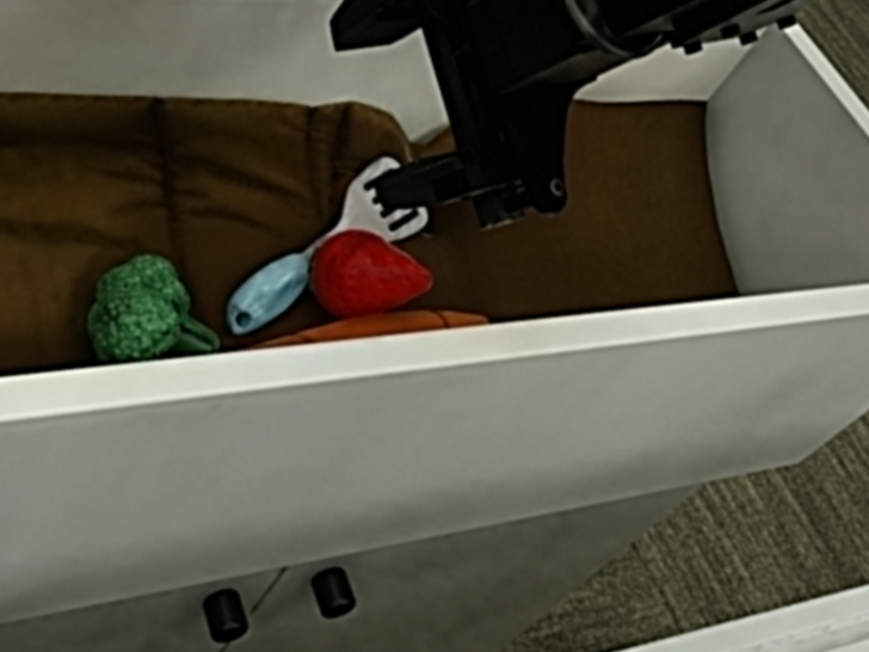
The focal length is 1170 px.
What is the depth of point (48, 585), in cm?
36.0
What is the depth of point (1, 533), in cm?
32.0
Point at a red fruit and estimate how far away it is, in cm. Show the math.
Pixel: (361, 277)
Edges: (315, 295), (402, 251)
Size in the image = sqrt((402 - 315)**2 + (295 - 251)**2) = 97 px
Actual size ~ 3.7 cm
Distance = focal length * actual size / size in the image = 1170 * 3.7 / 97 = 44.6 cm
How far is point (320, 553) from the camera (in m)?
0.419
